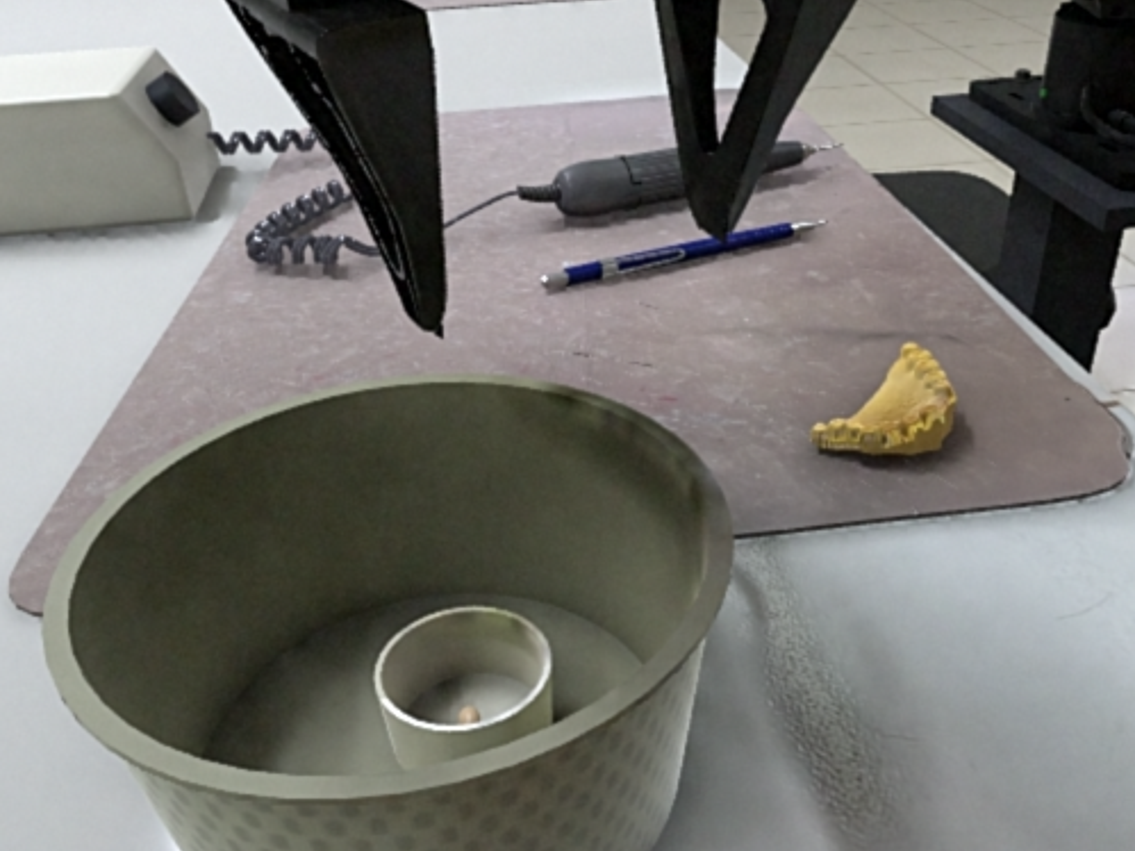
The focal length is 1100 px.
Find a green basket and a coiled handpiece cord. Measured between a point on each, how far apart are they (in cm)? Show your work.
Green basket: pixel (239, 758), depth ≈ 28.8 cm
Coiled handpiece cord: pixel (276, 224), depth ≈ 59.9 cm
Offset across the image ≈ 22.7 cm
Depth offset = 59.9 − 28.8 = 31.1 cm
Total distance = √(offset across the image² + depth offset²) = √(22.7² + 31.1²) = 38.5 cm
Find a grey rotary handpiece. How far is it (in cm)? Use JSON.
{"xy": [594, 185], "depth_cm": 58.9}
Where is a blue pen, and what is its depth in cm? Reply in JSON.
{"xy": [569, 278], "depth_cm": 52.7}
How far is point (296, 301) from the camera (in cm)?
52.9
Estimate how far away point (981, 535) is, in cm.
36.2
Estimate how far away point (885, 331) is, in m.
0.48
